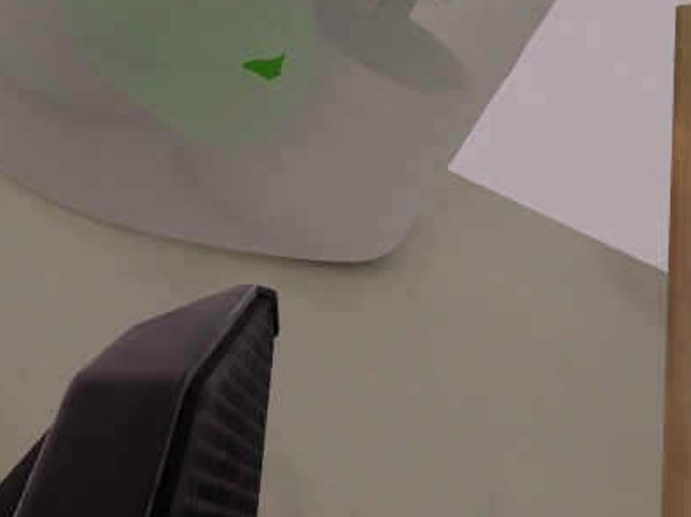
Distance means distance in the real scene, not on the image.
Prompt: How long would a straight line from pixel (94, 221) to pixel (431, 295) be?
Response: roughly 15.4 centimetres

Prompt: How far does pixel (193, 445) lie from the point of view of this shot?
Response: roughly 7.3 centimetres

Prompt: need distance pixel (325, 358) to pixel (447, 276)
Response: roughly 11.8 centimetres

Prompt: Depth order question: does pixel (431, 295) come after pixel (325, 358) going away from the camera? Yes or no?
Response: yes

